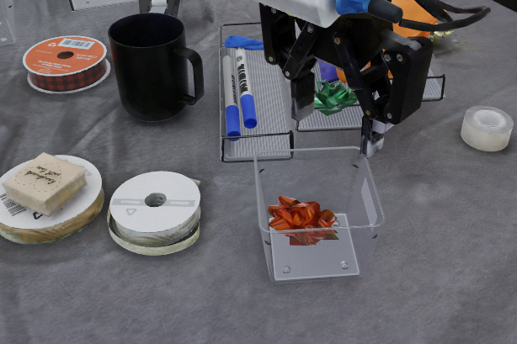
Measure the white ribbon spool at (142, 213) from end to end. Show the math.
True size ≈ 8.8 cm
Opposite edges: (107, 213), (200, 213)
Size in pixels = 200 - 107 = 93 px
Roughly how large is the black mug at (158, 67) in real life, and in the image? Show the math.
True size ≈ 12.5 cm
Opposite edges: (148, 12), (168, 119)
Size in pixels = √((168 - 148)² + (119 - 12)²) = 109 px
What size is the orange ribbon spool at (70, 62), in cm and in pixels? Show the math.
True size ≈ 9.2 cm
Opposite edges: (28, 73), (105, 55)
Size in pixels = √((105 - 28)² + (73 - 55)²) = 79 px
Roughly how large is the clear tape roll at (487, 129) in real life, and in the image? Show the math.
True size ≈ 5.2 cm
Opposite edges: (463, 122), (510, 134)
Size in pixels = √((510 - 463)² + (134 - 122)²) = 49 px
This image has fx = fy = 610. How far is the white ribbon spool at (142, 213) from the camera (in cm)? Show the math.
Depth = focal length · true size / size in pixels = 610 · 8.8 / 93 = 57.7 cm
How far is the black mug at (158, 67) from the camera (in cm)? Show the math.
Depth = focal length · true size / size in pixels = 610 · 12.5 / 109 = 70.0 cm
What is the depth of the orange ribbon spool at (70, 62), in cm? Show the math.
Depth = focal length · true size / size in pixels = 610 · 9.2 / 79 = 71.0 cm
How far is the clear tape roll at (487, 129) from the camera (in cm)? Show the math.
Depth = focal length · true size / size in pixels = 610 · 5.2 / 49 = 64.7 cm
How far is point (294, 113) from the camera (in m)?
0.503
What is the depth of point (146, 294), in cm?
50.9
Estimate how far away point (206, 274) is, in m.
0.529
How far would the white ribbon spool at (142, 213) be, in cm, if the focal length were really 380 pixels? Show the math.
Depth = focal length · true size / size in pixels = 380 · 8.8 / 93 = 36.0 cm
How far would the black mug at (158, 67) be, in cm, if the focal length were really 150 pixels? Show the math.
Depth = focal length · true size / size in pixels = 150 · 12.5 / 109 = 17.2 cm
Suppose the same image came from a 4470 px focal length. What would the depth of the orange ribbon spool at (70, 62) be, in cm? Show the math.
Depth = focal length · true size / size in pixels = 4470 · 9.2 / 79 = 520.6 cm
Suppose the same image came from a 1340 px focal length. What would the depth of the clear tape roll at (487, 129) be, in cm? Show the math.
Depth = focal length · true size / size in pixels = 1340 · 5.2 / 49 = 142.2 cm
